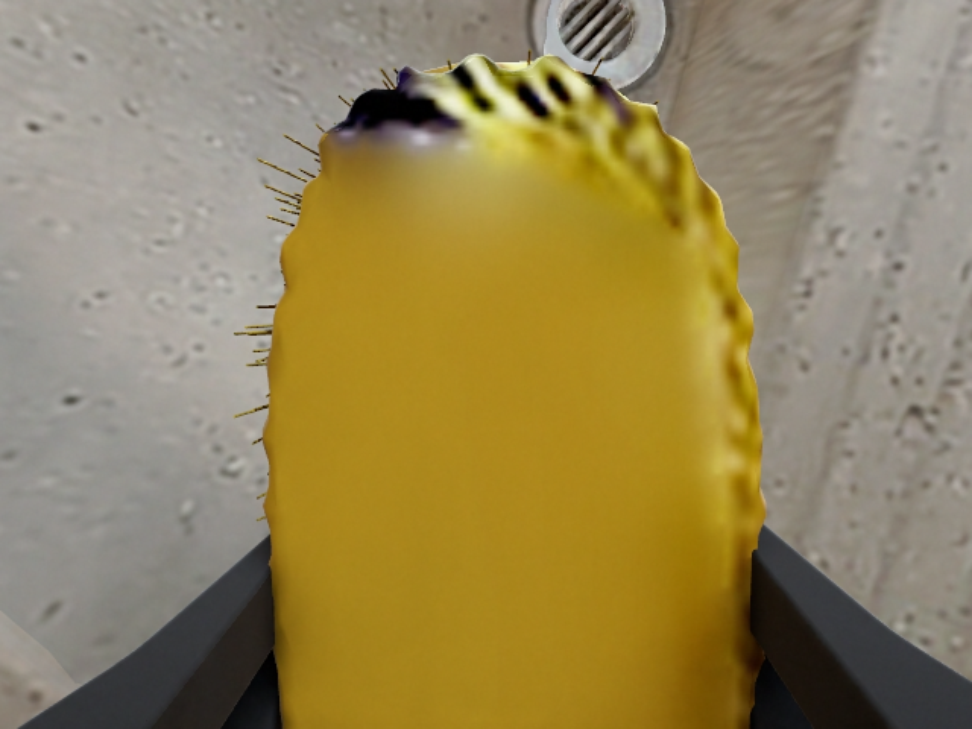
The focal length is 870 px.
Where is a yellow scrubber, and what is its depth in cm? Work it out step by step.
Location: (432, 430)
Edge pixels: (269, 388), (757, 388)
Size in pixels = 757 - 269 = 488 px
Physical size ~ 5.4 cm
Depth = focal length * physical size / size in pixels = 870 * 5.4 / 488 = 9.6 cm
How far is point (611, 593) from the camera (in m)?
0.10
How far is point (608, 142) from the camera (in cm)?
9.3
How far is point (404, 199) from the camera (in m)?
0.09
